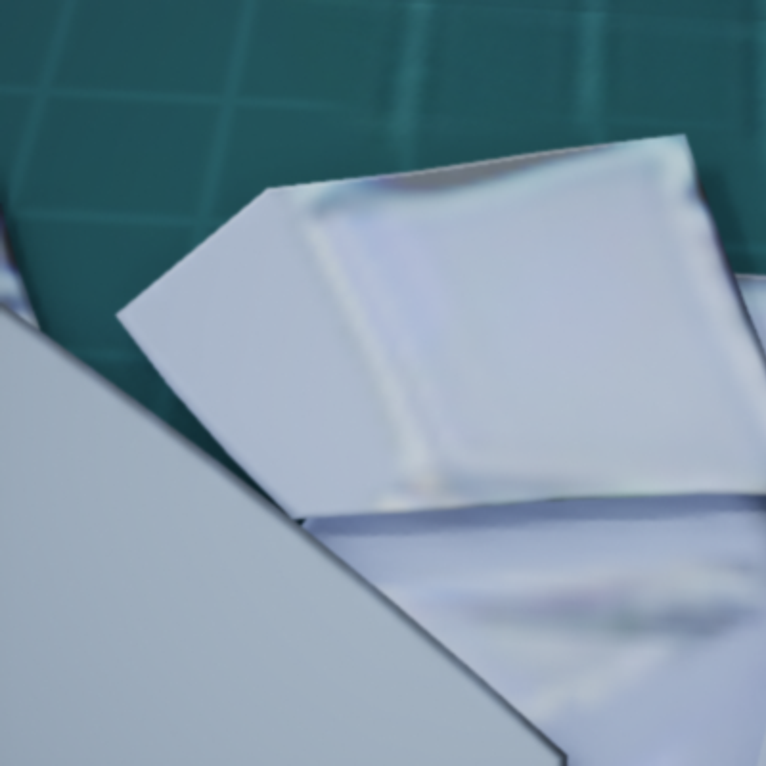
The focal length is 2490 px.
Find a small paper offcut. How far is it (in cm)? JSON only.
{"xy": [521, 359], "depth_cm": 30.2}
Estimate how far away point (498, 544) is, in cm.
28.5
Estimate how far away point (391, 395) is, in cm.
29.7
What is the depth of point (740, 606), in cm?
27.9
